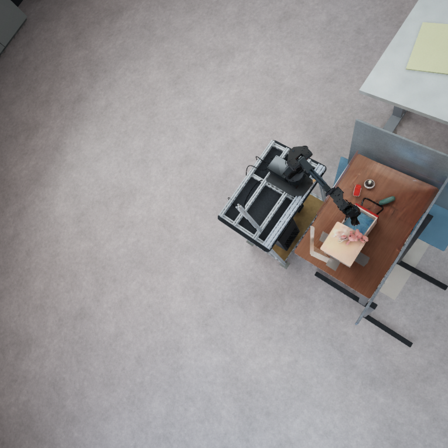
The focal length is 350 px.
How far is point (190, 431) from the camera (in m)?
2.341
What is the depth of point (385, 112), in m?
2.525
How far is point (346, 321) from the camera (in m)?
2.225
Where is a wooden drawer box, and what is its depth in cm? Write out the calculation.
Pixel: (341, 255)
Opposite edges: (320, 248), (366, 241)
Apparent size = √((366 - 320)² + (248 - 241)²) = 47 px
Physical size ≈ 20.2 cm
Distance from the camera = focal length · physical size / apparent size = 350 · 20.2 / 47 = 150.4 cm
